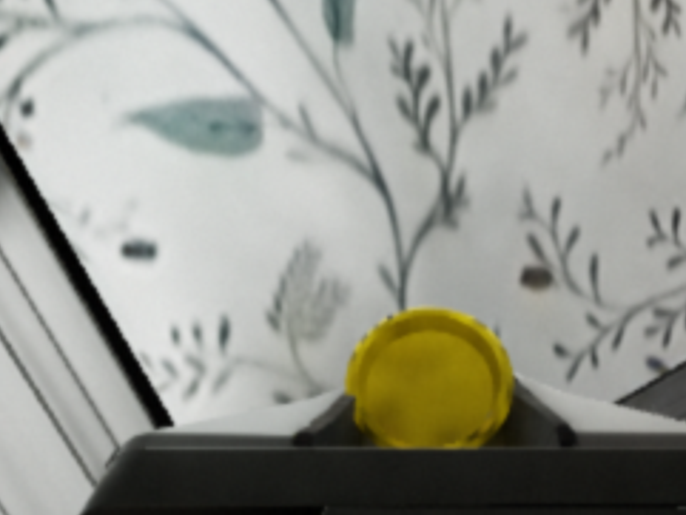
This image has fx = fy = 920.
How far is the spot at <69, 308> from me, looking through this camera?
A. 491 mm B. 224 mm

B

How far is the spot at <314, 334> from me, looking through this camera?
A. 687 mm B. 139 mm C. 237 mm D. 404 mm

C

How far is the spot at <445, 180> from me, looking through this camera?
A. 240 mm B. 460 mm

A

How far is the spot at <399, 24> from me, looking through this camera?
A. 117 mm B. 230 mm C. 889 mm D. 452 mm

B

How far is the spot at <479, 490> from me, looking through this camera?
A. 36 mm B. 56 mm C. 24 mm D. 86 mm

D

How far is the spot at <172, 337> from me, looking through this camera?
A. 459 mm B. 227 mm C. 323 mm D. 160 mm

B

